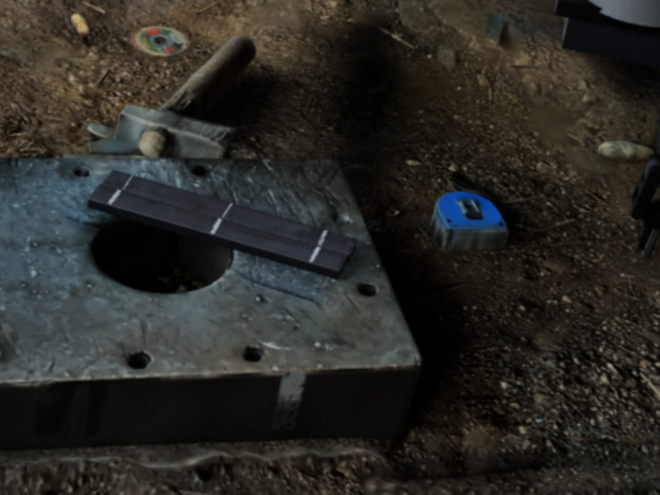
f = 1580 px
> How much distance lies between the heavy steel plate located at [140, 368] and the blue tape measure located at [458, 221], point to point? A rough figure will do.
0.4 m
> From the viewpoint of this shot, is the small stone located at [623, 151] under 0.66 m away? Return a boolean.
false
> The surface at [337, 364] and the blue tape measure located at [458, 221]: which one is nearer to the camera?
the surface at [337, 364]
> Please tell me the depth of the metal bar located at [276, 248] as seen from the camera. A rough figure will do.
1.2 m
